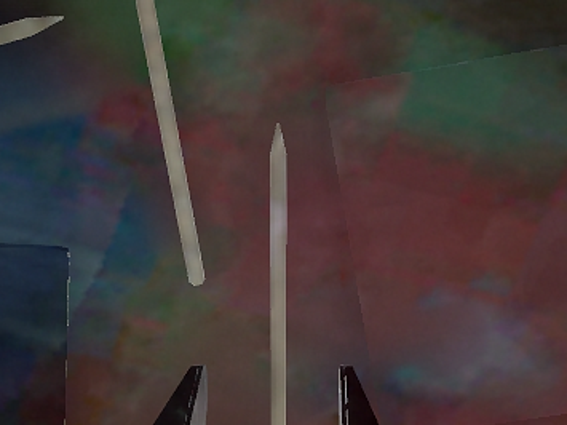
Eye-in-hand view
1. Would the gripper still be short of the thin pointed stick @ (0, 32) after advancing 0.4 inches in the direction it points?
Yes
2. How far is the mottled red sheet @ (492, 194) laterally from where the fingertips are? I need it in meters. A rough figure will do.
Right 0.03 meters
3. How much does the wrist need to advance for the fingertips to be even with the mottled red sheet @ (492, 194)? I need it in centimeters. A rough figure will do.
2 centimeters
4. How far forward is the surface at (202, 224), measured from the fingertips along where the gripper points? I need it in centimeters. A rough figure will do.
2 centimeters
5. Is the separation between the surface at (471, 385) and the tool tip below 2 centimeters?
No
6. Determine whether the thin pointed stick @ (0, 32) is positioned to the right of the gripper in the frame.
No
